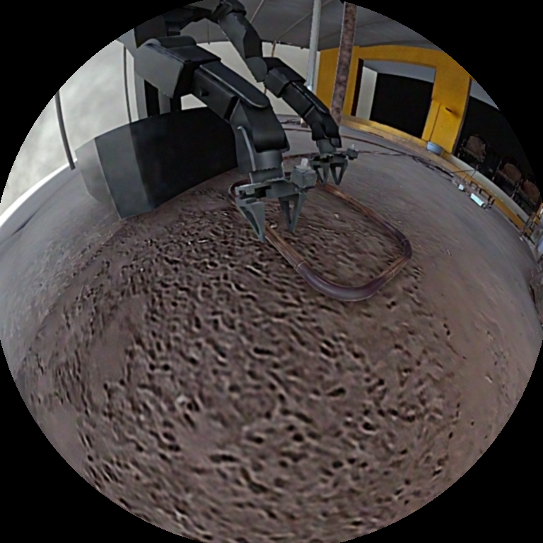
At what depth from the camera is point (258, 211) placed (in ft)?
0.92

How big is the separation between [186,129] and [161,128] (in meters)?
0.07

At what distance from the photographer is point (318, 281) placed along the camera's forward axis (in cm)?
28.5

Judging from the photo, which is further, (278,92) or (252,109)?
(278,92)

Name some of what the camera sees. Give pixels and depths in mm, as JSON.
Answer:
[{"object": "post", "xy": [340, 90], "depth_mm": 507}]

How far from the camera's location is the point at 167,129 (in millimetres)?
290

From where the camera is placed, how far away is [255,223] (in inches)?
12.86

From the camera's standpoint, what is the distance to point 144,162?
29.2 cm

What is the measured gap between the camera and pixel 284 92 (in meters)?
0.41

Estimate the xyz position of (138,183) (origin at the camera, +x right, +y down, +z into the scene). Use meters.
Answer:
(-0.282, -0.186, 0.310)

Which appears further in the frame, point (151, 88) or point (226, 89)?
point (151, 88)

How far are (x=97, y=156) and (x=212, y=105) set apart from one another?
26.2 centimetres

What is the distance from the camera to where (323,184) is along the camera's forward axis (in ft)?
1.71

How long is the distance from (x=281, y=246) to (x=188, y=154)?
1.067 ft

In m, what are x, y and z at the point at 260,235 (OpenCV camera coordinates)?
(-0.019, -0.061, 0.324)

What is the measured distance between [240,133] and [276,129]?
56mm

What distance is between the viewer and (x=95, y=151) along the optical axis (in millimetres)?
227

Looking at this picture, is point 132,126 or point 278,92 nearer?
point 132,126
